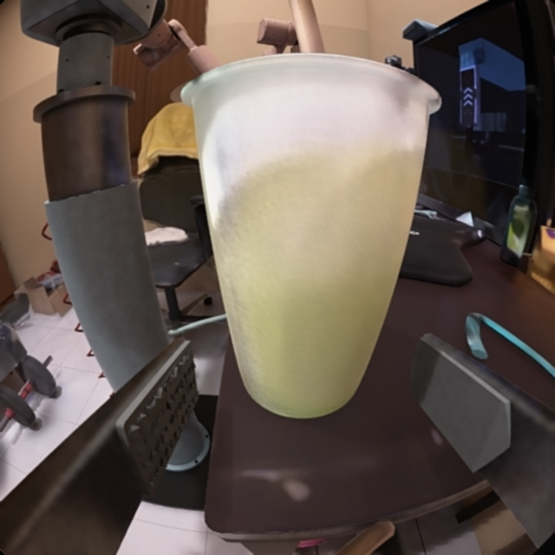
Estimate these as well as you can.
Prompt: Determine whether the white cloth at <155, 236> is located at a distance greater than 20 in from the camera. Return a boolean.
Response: True

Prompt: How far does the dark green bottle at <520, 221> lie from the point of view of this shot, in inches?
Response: 8.9 in

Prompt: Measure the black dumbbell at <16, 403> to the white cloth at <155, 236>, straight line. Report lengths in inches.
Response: 38.0 in

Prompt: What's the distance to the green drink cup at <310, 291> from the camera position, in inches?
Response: 2.7 in

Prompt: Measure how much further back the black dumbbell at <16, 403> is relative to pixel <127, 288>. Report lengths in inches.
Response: 6.9 in

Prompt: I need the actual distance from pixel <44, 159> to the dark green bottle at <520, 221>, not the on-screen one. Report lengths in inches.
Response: 26.3 in

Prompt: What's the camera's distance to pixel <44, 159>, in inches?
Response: 10.8 in

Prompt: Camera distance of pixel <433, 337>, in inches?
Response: 3.4 in

